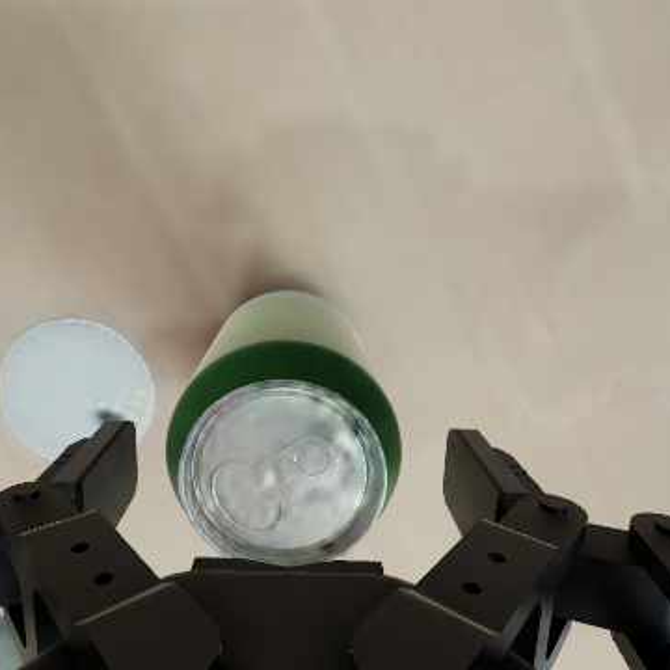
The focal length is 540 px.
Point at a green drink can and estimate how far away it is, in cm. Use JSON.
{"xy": [304, 384], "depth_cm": 13.1}
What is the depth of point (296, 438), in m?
0.14
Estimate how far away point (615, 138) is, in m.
0.23
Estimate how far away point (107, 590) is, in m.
0.07
